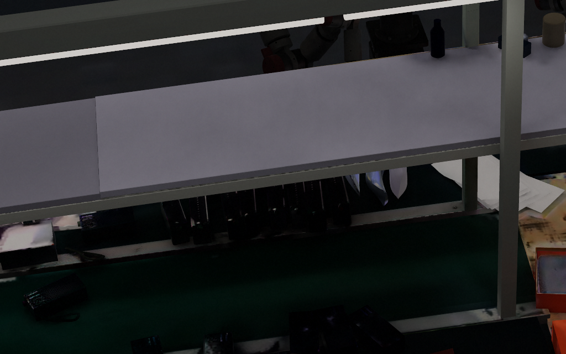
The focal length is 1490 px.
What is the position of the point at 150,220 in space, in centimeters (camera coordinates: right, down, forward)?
(-36.8, 12.2, 412.0)

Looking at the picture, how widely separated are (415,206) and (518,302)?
46.3cm

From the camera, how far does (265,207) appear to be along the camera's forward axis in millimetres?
4128

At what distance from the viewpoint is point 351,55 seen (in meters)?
4.169

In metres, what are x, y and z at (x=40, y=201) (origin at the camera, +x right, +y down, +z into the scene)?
(-0.547, 0.054, 3.360)

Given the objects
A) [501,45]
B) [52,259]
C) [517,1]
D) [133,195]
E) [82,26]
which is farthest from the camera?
[52,259]

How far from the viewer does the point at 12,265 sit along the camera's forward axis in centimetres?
399.3

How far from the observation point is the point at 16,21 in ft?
9.264

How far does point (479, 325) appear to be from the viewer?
3695 millimetres

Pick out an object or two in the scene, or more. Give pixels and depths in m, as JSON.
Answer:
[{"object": "box", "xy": [23, 246], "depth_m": 3.976}]

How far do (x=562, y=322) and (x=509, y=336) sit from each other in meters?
0.136

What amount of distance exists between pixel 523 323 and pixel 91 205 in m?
1.116

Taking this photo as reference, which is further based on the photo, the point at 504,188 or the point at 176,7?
the point at 504,188

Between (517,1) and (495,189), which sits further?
(495,189)

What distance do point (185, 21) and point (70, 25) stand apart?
21.8cm

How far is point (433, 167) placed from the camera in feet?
13.829

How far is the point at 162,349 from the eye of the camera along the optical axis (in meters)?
3.723

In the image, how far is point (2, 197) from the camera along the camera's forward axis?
11.092 feet
